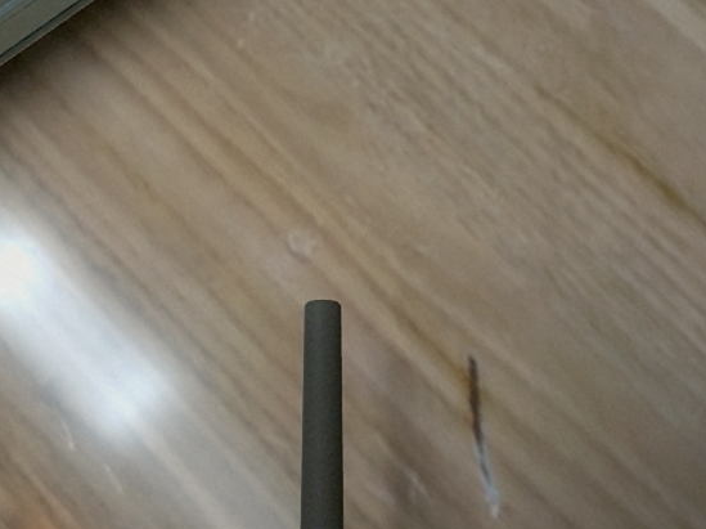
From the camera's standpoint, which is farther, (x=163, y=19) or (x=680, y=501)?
(x=163, y=19)

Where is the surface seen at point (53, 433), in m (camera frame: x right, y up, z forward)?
(-0.071, -0.040, 0.181)

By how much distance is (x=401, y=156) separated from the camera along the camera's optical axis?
19.7 centimetres

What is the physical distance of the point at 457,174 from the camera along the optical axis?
19.7 centimetres

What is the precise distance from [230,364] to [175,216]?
0.130 ft

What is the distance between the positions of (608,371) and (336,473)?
84mm

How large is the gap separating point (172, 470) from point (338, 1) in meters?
0.127

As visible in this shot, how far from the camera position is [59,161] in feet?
0.636

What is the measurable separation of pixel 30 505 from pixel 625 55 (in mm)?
187

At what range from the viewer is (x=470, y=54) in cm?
20.3

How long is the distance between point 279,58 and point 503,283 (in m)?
0.083

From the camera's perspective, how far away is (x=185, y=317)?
0.614ft

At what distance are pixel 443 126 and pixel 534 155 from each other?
0.081ft

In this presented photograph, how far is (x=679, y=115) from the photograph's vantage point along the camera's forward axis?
7.95 inches

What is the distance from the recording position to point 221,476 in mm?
180

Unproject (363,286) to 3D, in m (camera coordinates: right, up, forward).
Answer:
(0.003, -0.005, 0.190)

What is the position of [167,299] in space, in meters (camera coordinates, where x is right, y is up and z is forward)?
(-0.045, -0.009, 0.188)

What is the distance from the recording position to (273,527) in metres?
0.178

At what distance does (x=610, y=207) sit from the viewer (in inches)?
7.72
